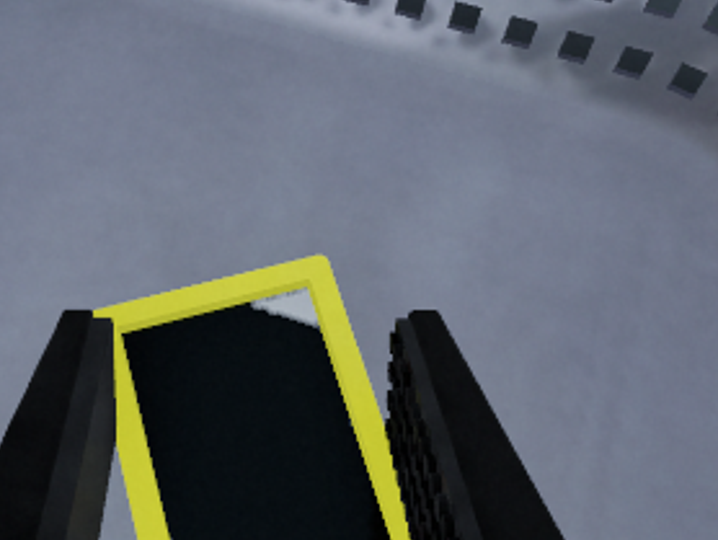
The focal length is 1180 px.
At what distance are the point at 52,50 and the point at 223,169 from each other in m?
0.050

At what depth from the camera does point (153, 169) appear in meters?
0.247

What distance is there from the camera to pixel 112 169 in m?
0.246

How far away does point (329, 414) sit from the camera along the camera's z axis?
0.184 m

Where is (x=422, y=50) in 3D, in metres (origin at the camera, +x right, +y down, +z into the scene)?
(0.014, -0.048, 0.259)

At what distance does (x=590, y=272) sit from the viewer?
0.245 metres

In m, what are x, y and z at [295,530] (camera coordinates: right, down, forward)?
(-0.010, 0.038, 0.176)

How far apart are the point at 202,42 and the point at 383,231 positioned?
0.062 m

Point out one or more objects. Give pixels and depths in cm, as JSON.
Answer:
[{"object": "grey basket", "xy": [32, 127], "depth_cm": 24.8}]

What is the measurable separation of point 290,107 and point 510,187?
5.0 cm

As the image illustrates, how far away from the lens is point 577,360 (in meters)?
0.236

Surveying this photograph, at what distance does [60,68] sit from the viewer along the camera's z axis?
10.08 inches

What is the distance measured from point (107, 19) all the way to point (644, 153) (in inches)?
4.84

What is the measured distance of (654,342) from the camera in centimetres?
24.0

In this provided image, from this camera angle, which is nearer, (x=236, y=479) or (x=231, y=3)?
(x=236, y=479)

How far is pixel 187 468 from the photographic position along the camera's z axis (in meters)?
0.179
